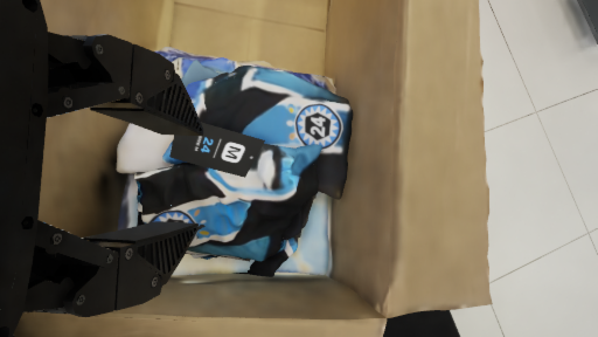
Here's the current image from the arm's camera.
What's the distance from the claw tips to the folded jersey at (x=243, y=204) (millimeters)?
200 mm.
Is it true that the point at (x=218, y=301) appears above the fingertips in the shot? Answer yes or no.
No.
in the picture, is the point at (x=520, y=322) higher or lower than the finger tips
Lower.
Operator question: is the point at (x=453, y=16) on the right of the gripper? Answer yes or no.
Yes.
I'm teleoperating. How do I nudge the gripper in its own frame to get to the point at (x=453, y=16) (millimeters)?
Right: 253 mm / up: 208 mm / forward: 209 mm.
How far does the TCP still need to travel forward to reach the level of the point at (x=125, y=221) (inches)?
8.8 in.
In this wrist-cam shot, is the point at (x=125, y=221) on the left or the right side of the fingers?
Left.
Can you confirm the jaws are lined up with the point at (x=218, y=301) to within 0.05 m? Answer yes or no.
No.
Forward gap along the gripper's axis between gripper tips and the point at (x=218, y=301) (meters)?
0.104 m.
